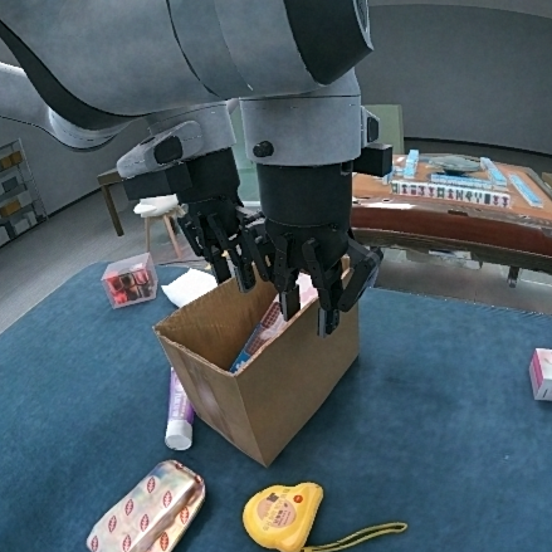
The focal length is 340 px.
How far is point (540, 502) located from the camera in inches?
9.27

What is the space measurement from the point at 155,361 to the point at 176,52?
51.4 centimetres

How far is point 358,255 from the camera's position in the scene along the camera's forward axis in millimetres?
263

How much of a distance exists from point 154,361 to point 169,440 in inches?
7.69

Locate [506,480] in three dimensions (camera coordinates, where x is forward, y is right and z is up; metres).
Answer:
(0.273, 0.268, -0.219)

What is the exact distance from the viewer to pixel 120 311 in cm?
70.3

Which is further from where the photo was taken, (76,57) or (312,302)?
(312,302)

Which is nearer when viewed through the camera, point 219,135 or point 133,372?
point 219,135

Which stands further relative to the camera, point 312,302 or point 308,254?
point 312,302

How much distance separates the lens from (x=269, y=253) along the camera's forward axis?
33.5 centimetres

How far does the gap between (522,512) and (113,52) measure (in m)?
0.498

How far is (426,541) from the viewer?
9.46 inches

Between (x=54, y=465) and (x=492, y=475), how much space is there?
0.577 metres

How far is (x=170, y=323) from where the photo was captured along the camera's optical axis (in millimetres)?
366

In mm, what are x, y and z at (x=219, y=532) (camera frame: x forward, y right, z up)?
(280, -56, -267)

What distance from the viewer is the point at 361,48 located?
0.124 meters

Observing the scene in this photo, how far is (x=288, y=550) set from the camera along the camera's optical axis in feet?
0.780
